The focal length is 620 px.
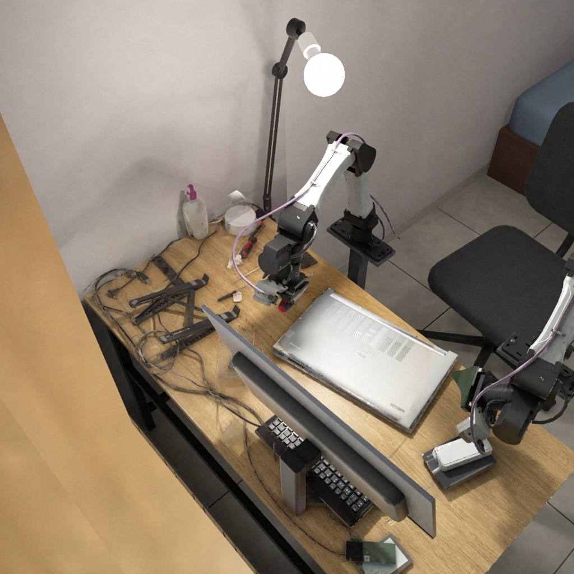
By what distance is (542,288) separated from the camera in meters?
2.100

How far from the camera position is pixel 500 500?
4.419 ft

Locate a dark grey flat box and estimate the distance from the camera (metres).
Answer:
[465, 475], 1.363 metres

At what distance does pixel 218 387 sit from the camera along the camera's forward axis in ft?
5.073

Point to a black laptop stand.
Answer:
(176,292)

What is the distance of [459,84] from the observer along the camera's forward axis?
2546 millimetres

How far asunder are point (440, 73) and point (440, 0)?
31.6cm

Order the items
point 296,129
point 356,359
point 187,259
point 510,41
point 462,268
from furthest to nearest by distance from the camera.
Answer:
1. point 510,41
2. point 462,268
3. point 296,129
4. point 187,259
5. point 356,359

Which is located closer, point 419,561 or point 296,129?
point 419,561

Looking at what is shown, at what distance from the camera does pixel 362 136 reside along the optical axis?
2.284 m

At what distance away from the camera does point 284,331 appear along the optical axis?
5.438 feet

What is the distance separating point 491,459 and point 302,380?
47.3cm

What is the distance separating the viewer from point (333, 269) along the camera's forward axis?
1.800 meters

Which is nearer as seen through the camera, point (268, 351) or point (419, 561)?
point (419, 561)

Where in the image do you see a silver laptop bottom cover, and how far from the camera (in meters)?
(357, 343), 1.595 meters

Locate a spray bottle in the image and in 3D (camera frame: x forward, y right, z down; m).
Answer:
(190, 210), at (1.797, -0.278, -0.222)

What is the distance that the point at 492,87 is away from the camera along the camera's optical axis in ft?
9.059

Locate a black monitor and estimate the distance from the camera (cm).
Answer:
(402, 502), 106.6 cm

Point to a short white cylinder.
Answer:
[235, 208]

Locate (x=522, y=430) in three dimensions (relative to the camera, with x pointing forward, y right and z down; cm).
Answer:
(118.3, 44.8, 27.3)

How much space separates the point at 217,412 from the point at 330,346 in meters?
0.332

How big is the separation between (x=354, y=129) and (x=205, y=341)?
1024 millimetres

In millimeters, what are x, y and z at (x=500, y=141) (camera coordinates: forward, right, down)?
(3053, 1049, -716)
